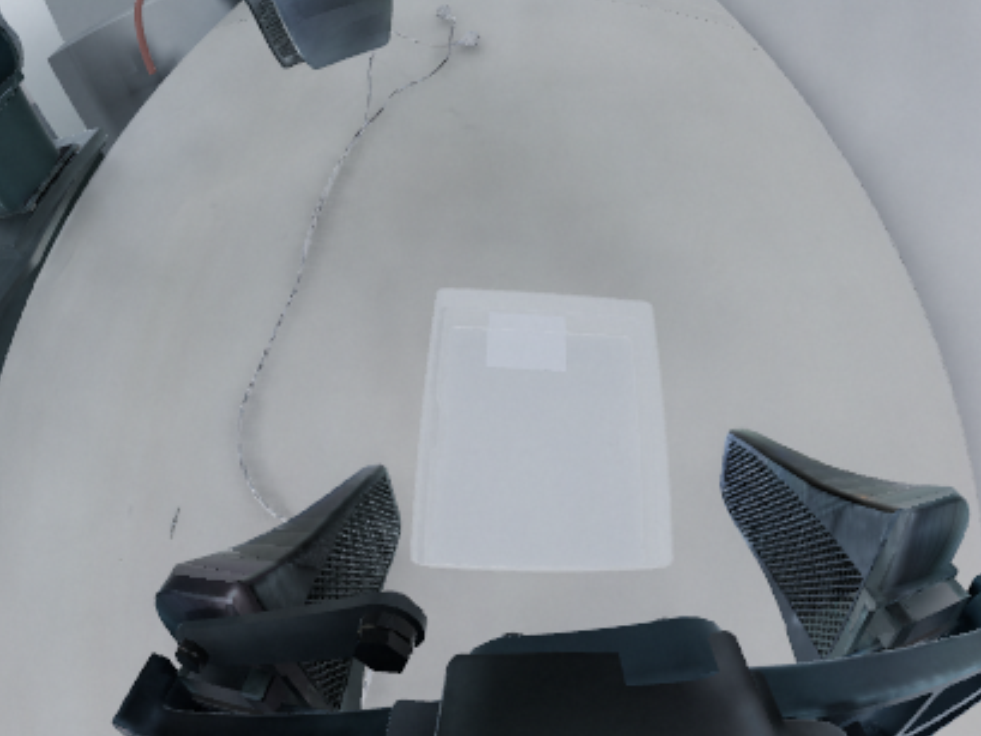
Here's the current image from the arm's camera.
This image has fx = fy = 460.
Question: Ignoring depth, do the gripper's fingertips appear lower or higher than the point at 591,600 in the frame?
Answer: higher

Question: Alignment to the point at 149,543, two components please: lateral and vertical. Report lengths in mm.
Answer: left 191 and down 57

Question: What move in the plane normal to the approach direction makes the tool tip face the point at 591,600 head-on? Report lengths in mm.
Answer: right 17 and down 74

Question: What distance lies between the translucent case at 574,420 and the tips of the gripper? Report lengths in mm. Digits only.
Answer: 42

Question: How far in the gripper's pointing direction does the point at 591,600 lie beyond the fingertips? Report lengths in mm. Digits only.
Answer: 21

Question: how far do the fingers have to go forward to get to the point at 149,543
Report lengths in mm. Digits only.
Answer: 14

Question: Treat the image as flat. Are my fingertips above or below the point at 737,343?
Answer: below

